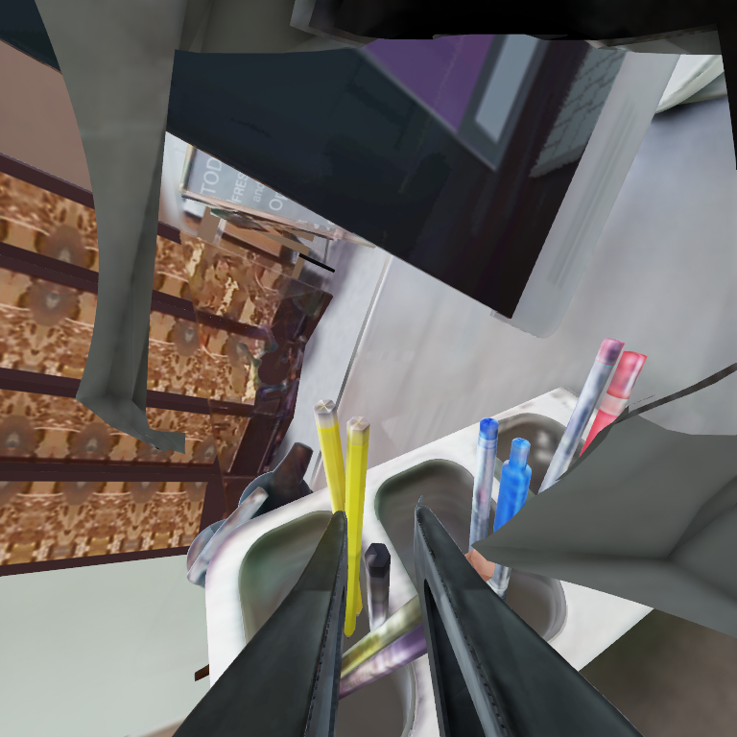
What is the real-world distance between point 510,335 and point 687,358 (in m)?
0.110

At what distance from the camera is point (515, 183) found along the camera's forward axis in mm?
133

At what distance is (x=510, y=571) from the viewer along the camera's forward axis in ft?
0.507

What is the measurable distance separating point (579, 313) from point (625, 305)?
0.088 ft

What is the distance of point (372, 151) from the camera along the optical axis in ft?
0.343

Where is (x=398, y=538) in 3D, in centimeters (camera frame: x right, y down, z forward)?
(2.0, 11.1, 20.9)

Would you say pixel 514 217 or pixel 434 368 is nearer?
pixel 514 217

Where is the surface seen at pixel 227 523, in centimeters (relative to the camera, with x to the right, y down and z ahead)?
(-10.9, 12.0, 24.8)

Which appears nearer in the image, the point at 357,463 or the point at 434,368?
the point at 357,463

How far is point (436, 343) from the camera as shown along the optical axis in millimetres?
332

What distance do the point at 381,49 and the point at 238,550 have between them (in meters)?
0.195

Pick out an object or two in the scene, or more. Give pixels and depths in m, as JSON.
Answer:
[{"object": "yellow-green pencil", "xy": [404, 617], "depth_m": 0.104}, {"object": "clear pen", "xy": [587, 395], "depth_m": 0.168}, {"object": "dark pencil", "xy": [375, 568], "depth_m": 0.088}, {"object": "purple pencil", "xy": [399, 654], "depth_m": 0.106}]

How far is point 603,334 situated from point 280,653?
9.84 inches

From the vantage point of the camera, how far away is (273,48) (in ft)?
0.055

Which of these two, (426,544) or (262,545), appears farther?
(262,545)

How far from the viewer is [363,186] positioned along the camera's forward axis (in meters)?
0.106

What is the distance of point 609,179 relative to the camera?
0.161 m

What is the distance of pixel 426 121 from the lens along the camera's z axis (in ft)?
0.359
